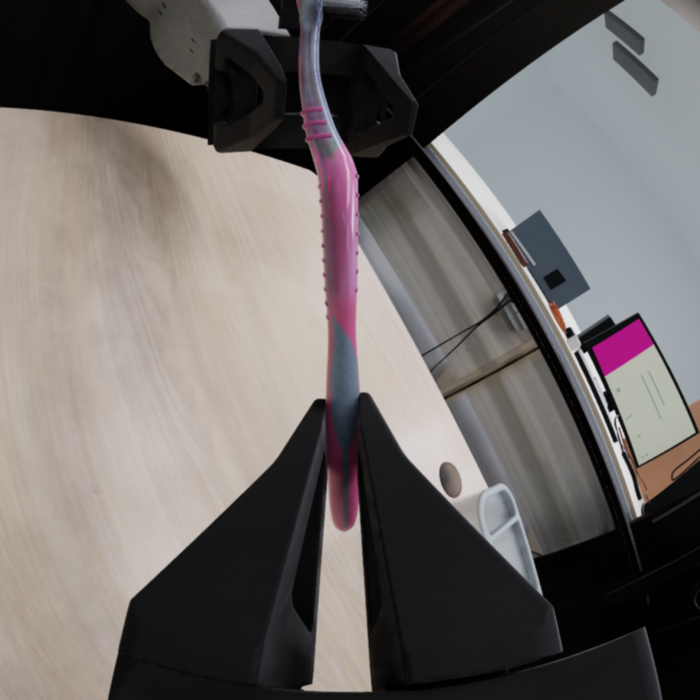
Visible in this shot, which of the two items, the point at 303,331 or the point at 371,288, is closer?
the point at 303,331

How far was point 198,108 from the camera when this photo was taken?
3.695 ft

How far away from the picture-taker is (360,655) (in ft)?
0.728

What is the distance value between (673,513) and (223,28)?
157.4 centimetres

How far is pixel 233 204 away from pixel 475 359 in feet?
3.830

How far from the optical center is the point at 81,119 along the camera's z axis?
274 millimetres

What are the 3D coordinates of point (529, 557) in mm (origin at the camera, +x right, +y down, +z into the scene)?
(156, 180, 254)

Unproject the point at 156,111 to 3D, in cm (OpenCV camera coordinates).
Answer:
(-73.6, -91.1, 104.4)

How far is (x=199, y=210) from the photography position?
0.350 m

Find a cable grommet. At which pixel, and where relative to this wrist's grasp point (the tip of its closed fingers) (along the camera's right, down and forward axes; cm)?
[454, 480], offset (13.5, 14.7, 32.3)

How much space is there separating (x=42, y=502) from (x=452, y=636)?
0.735 feet

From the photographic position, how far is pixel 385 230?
1546 mm

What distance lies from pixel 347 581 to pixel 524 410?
119.3 centimetres

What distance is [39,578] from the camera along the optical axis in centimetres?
11.8

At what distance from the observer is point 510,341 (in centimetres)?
126.3

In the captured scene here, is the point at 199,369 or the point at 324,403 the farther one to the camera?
the point at 199,369

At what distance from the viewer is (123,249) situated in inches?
10.26

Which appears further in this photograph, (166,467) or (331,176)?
(166,467)
